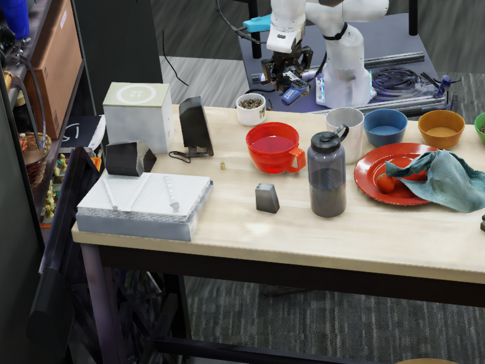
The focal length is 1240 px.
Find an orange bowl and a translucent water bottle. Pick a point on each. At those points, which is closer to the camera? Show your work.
Orange bowl: at (448, 130), depth ≈ 326.6 cm
Translucent water bottle: at (325, 188), depth ≈ 296.2 cm
Depths: 296.2 < 326.6
Closer to the camera: translucent water bottle
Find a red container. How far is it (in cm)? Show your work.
Pixel: (269, 138)
Opposite edges: (249, 154), (298, 143)
Size in the image = √((298 - 249)² + (154 - 143)²) = 50 px
Real size ≈ 13.0 cm
Distance = focal length · real size / size in the image = 1240 · 13.0 / 50 = 322.4 cm
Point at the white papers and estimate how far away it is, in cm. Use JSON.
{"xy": [156, 200], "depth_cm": 303.7}
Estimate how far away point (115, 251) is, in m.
3.088
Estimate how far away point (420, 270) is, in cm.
285.1
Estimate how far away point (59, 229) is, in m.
3.453
